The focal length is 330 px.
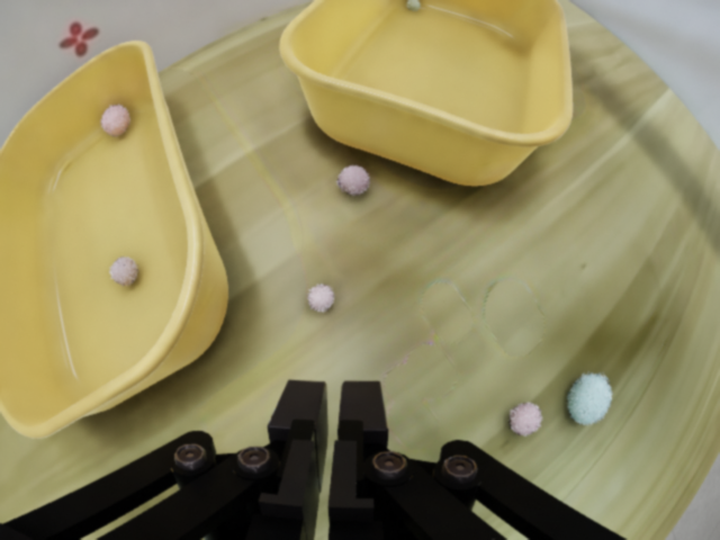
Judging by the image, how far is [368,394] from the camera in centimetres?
6.0

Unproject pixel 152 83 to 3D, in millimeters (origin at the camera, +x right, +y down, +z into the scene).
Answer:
(-116, -104, 136)

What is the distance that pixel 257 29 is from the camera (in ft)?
0.809

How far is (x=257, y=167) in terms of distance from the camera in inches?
7.69

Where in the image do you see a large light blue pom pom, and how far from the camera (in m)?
[590,405], 0.131 m

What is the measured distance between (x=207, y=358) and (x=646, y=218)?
12.87 inches

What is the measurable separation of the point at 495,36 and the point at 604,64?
0.501ft

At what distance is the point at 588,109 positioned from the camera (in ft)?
0.729

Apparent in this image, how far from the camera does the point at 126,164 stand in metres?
0.196

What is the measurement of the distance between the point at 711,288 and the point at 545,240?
20.7 cm

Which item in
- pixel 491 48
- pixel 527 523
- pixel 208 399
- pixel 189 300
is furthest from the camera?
pixel 491 48

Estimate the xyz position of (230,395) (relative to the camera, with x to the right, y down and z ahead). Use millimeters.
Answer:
(-68, 66, 154)

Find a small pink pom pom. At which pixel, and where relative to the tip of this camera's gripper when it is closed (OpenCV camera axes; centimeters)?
[127,269], offset (-13.0, -3.1, 8.4)

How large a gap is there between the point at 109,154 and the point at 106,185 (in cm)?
3.2

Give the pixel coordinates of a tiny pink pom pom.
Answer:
[326,295]

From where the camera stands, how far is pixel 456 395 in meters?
0.156

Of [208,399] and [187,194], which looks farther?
[208,399]

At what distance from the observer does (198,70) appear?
0.753ft

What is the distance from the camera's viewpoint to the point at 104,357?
15.4 centimetres
